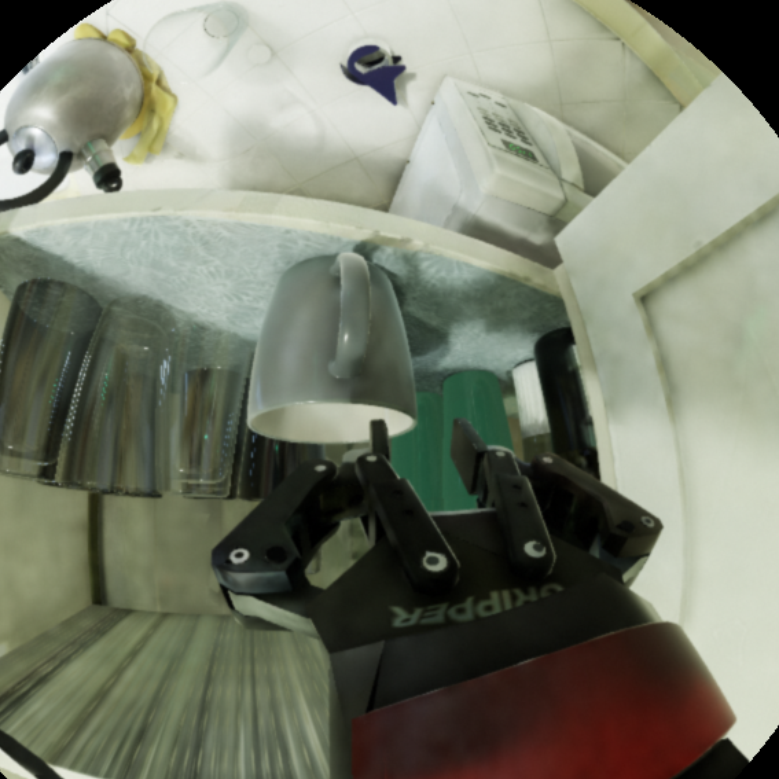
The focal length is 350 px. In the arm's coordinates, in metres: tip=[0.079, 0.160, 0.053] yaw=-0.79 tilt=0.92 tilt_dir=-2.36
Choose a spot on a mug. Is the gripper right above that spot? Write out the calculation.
Mug: at (313, 308)
Going straight down, the gripper lands at: (404, 263)
Error right in the image ≈ -0.051 m
Error up in the image ≈ 0.020 m, ignoring height (the point only appears below the landing spot because of the viewpoint)
Image right, in the arm's axes = (cos(yaw), sin(yaw)) = (cos(-0.79), sin(-0.79)) = (0.704, -0.710)
Image up, in the arm's axes = (-sin(yaw), cos(yaw)) = (0.710, 0.704)
Move = error right · image right + error up · image up = -0.051 · (0.704, -0.710) + 0.020 · (0.710, 0.704) = (-0.022, 0.050) m
New position = tip + move = (0.079, 0.160) + (-0.022, 0.050) = (0.057, 0.210) m
Distance to move = √((-0.022)² + 0.050²) = 0.055 m
Lined up (within 0.02 m)? 0.055 ≥ 0.02, so no
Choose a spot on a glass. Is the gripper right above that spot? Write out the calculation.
Glass: at (135, 346)
Going straight down, the gripper lands at: (404, 263)
Error right in the image ≈ -0.176 m
Error up in the image ≈ -0.004 m
Image right, in the arm's axes = (cos(yaw), sin(yaw)) = (cos(-0.79), sin(-0.79)) = (0.704, -0.710)
Image up, in the arm's axes = (-sin(yaw), cos(yaw)) = (0.710, 0.704)
Move = error right · image right + error up · image up = -0.176 · (0.704, -0.710) + (-0.004) · (0.710, 0.704) = (-0.127, 0.122) m
New position = tip + move = (0.079, 0.160) + (-0.127, 0.122) = (-0.048, 0.282) m
Distance to move = √((-0.127)² + 0.122²) = 0.176 m
Lined up (within 0.02 m)? 0.176 ≥ 0.02, so no
